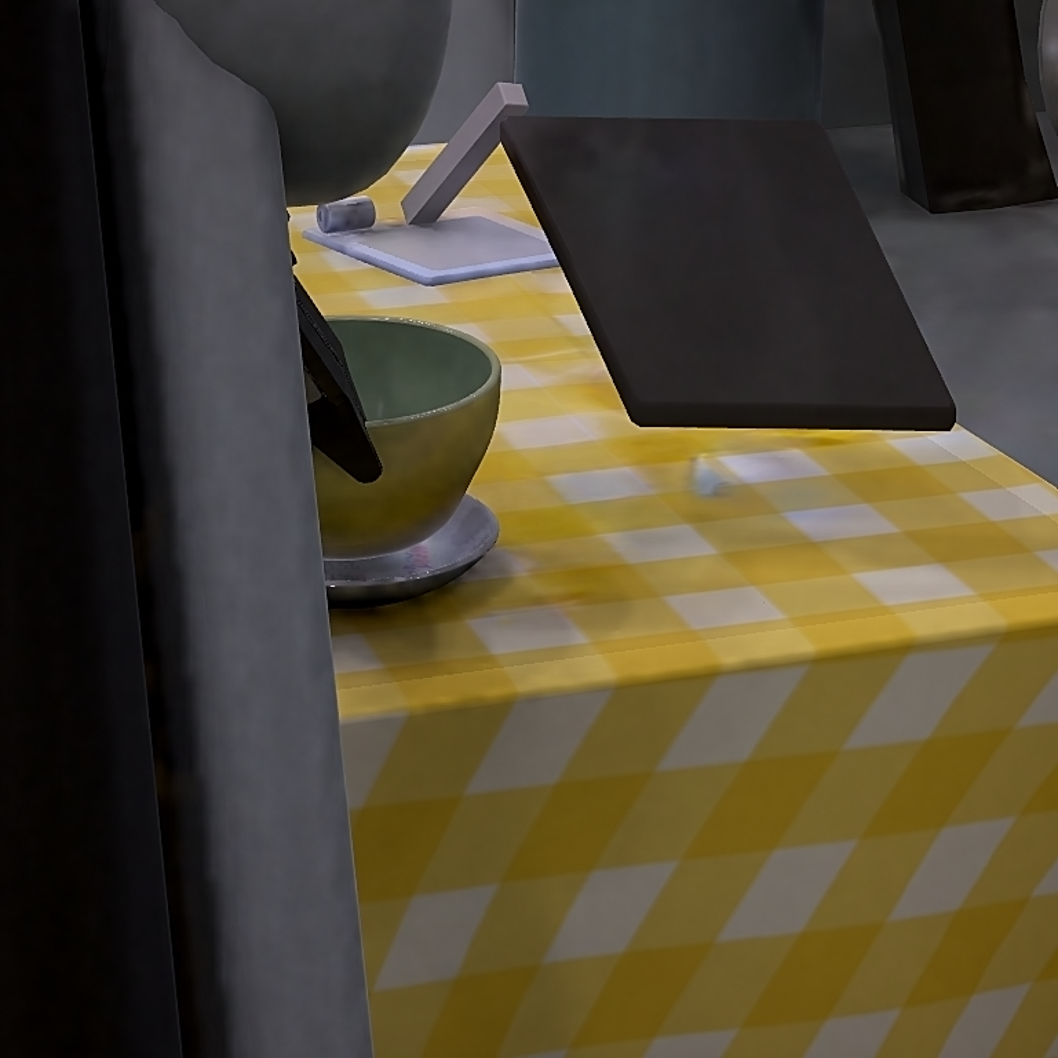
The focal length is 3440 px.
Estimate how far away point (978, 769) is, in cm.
101.5
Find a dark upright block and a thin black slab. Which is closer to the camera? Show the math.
Dark upright block: pixel (944, 163), depth ≈ 279.9 cm
Thin black slab: pixel (780, 276), depth ≈ 104.0 cm
Comparison: 104.0 < 279.9
Closer to the camera: thin black slab
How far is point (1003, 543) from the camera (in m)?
1.06
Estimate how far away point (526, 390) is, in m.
1.19
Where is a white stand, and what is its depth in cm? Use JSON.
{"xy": [427, 233], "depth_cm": 136.7}
